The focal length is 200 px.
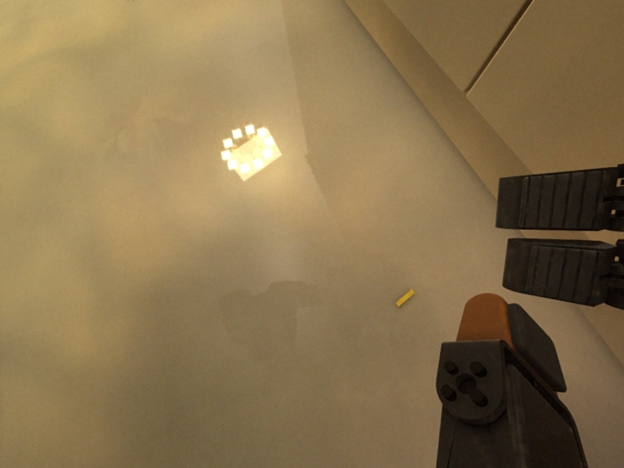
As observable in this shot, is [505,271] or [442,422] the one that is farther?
[505,271]

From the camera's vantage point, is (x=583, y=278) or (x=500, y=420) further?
(x=583, y=278)

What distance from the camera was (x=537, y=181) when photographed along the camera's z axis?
78mm

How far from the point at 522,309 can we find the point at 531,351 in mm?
18

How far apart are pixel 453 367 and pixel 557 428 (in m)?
0.027

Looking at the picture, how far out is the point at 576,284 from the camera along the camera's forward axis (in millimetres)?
76

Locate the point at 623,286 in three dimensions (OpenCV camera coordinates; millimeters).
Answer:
(116, 19, 73)

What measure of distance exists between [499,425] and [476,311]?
0.143 feet

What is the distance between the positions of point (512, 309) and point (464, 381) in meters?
0.035

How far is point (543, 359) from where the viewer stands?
0.066 m

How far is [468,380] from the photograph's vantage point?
6.4 centimetres

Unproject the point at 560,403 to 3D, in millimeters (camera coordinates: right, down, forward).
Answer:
(81, 55, 64)

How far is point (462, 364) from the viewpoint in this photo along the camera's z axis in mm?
66

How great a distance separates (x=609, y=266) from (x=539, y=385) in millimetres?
54

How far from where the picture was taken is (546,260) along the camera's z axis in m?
0.079

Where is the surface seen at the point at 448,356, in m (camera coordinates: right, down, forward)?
(0.050, 0.045, 0.072)

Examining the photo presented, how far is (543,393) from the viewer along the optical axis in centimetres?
6.5

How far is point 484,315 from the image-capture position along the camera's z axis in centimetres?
8.1

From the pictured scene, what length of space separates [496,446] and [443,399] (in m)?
0.014

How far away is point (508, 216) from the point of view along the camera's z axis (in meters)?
0.087
